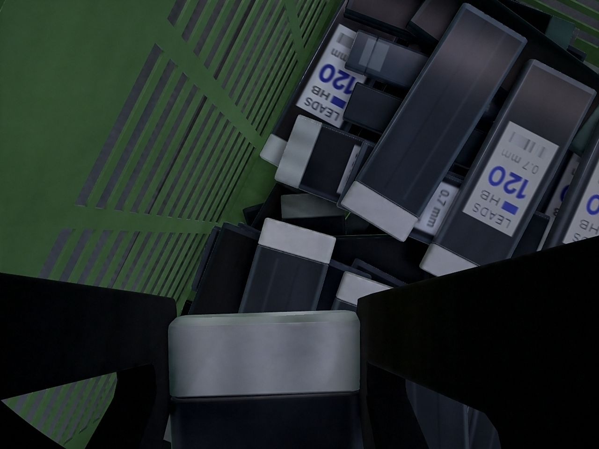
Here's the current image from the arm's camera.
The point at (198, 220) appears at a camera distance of 248 millimetres.
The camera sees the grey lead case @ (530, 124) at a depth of 227 millimetres.
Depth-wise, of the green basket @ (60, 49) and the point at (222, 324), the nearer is the point at (222, 324).
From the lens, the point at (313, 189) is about 245 millimetres away.
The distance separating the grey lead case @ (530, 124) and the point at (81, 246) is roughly 237 millimetres.
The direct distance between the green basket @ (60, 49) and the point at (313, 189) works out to 148 millimetres.
